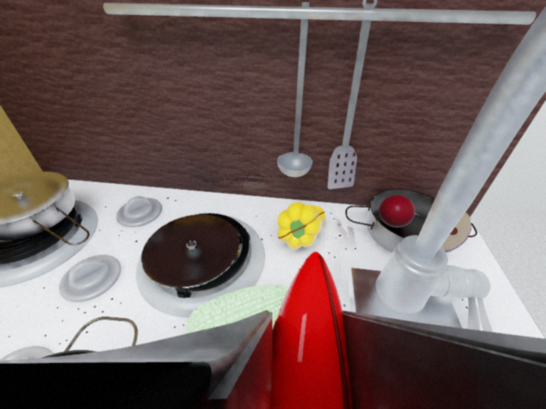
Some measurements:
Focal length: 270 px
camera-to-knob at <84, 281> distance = 25 cm
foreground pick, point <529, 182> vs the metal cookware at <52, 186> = the metal cookware at <52, 186>
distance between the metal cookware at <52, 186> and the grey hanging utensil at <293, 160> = 27 cm
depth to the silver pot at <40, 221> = 27 cm
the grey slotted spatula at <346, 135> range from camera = 28 cm
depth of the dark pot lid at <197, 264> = 25 cm
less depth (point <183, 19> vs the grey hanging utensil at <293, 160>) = point <183, 19>
